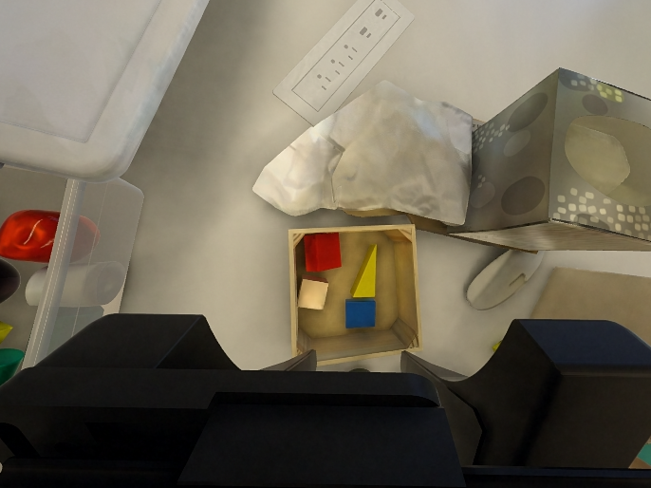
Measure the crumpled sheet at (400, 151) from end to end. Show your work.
Real size: about 19.1 cm
Edges: (290, 145), (471, 156)
Size in the image = sqrt((471 - 290)^2 + (156 - 145)^2) = 181 px
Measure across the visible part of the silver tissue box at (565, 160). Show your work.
Real size: about 15.1 cm
Edges: (565, 250), (566, 69)
Size in the image = sqrt((566 - 565)^2 + (250 - 69)^2) = 181 px
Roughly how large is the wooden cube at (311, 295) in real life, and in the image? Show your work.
Real size: about 3.5 cm
Edges: (309, 308), (315, 276)
Size in the image = sqrt((315 - 309)^2 + (308 - 276)^2) = 33 px
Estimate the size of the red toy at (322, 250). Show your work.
Real size: about 3.9 cm
Edges: (321, 233), (324, 270)
Size in the image = sqrt((324 - 321)^2 + (270 - 233)^2) = 37 px
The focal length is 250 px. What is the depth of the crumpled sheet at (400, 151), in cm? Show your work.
Depth = focal length * real size / size in the image = 250 * 19.1 / 181 = 26.4 cm
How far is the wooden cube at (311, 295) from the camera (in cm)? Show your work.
Depth = focal length * real size / size in the image = 250 * 3.5 / 33 = 26.5 cm
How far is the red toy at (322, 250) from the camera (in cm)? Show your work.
Depth = focal length * real size / size in the image = 250 * 3.9 / 37 = 26.4 cm
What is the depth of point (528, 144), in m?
0.194
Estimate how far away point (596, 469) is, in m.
0.031
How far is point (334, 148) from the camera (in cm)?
27.9
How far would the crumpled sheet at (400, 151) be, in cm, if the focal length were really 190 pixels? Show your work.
Depth = focal length * real size / size in the image = 190 * 19.1 / 181 = 20.0 cm
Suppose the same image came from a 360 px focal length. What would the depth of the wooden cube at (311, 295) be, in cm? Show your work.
Depth = focal length * real size / size in the image = 360 * 3.5 / 33 = 38.2 cm
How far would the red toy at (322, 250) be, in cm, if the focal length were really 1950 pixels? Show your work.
Depth = focal length * real size / size in the image = 1950 * 3.9 / 37 = 205.5 cm
